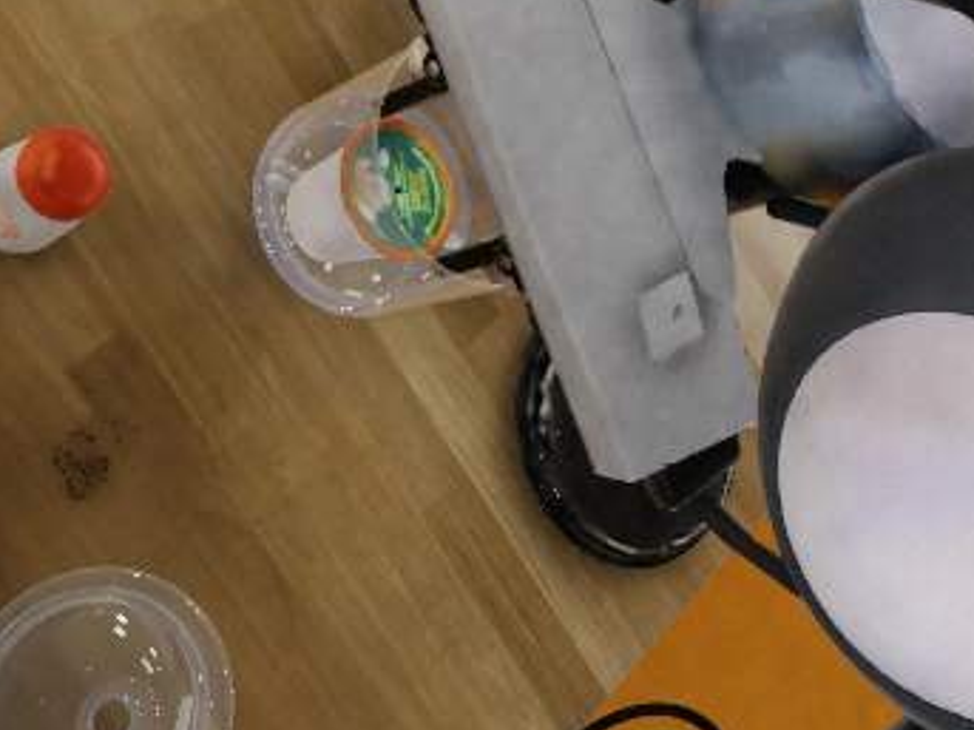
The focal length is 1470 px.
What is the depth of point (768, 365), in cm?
24.1
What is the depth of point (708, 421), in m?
0.321
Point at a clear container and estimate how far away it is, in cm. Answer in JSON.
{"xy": [316, 211], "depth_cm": 49.7}
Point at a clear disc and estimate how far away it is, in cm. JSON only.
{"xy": [140, 683], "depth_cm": 45.6}
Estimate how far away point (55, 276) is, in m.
0.493
